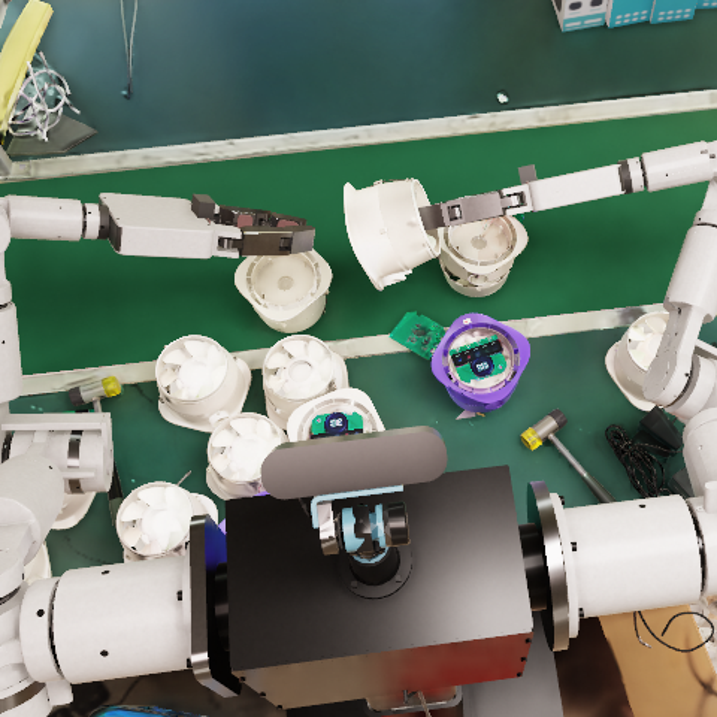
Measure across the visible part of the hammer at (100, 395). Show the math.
True size ≈ 8.0 cm
Opposite edges: (72, 404), (120, 390)
Apparent size = √((120 - 72)² + (404 - 390)²) = 50 px
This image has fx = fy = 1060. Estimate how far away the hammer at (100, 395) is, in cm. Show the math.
Distance from the camera = focal length · true size / apparent size = 1060 · 8.0 / 50 = 169.6 cm
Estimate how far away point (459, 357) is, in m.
1.68
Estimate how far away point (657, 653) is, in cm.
192.2
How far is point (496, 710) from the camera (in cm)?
200.2
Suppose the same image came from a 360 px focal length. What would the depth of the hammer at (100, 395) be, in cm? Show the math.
Distance from the camera = focal length · true size / apparent size = 360 · 8.0 / 50 = 57.6 cm
